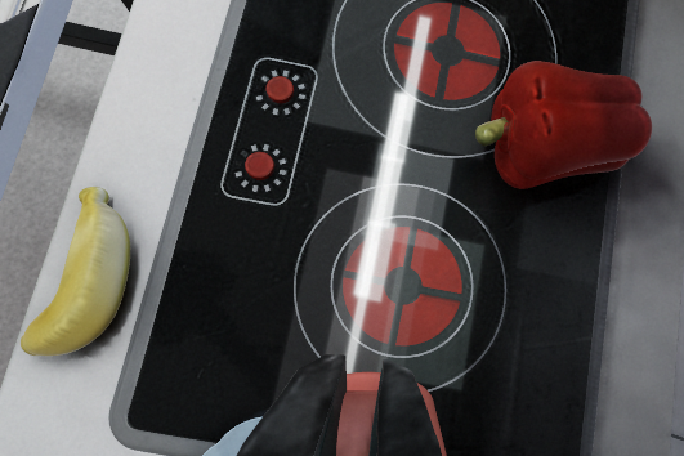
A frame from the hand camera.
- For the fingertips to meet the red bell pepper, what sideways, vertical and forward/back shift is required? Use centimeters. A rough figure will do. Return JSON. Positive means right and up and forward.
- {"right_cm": 7, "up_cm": 6, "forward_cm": 8}
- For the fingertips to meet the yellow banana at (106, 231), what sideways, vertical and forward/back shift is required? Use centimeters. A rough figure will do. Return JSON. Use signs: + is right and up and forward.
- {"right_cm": -10, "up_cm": 2, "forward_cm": 7}
